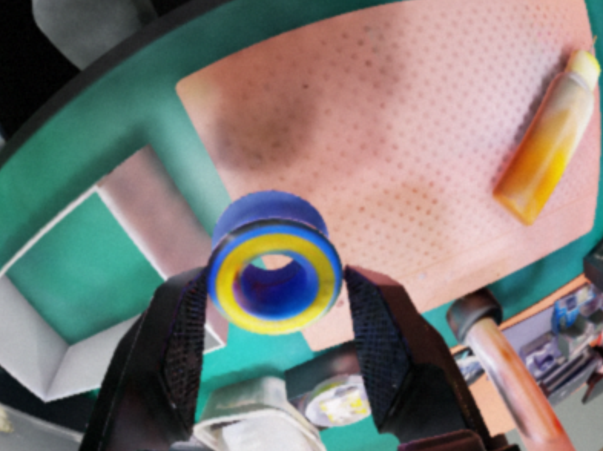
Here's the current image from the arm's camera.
Question: Relative to the gripper, is the white open box seen at (x=0, y=333) on the left?
Answer: Yes.

Question: Relative to the gripper, is the bottle seen at (x=557, y=117) on the left?
Answer: No.

Question: Along the direction of approach, how far does the bottle seen at (x=557, y=117) lie ahead of the tips? Write numbers in words.
Answer: Thirty-eight millimetres.

Question: how far is the white open box seen at (x=0, y=333) in front of gripper along the direction its pointing
Write numbers in words.
Answer: Twenty-five millimetres.

